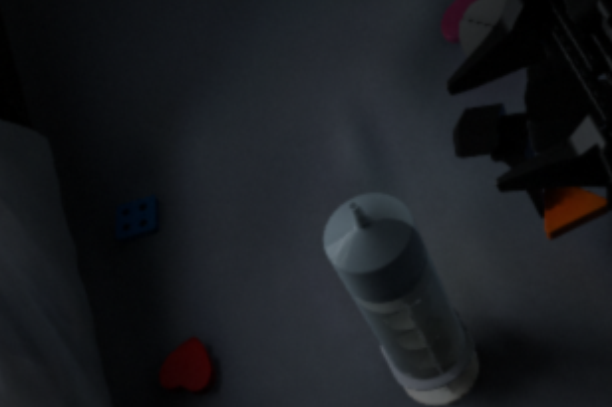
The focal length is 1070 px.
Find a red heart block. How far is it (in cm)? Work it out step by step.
Pixel: (191, 358)
Endpoints: (167, 390), (210, 355)
Apparent size = sqrt((210 - 167)**2 + (390 - 355)**2) = 55 px
Real size ~ 5.4 cm
Distance = focal length * real size / apparent size = 1070 * 5.4 / 55 = 105.1 cm
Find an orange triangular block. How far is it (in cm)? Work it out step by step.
Pixel: (561, 203)
Endpoints: (544, 213), (606, 213)
Apparent size = 606 - 544 = 62 px
Real size ~ 5.3 cm
Distance = focal length * real size / apparent size = 1070 * 5.3 / 62 = 91.5 cm
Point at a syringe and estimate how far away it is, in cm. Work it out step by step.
Pixel: (382, 290)
Endpoints: (365, 318), (440, 281)
Apparent size = sqrt((440 - 365)**2 + (318 - 281)**2) = 84 px
Real size ~ 6.5 cm
Distance = focal length * real size / apparent size = 1070 * 6.5 / 84 = 82.8 cm
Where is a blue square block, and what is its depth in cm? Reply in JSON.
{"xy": [142, 223], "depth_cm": 115.9}
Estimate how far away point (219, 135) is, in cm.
118.5
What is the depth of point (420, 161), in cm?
108.5
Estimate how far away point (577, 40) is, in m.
0.685
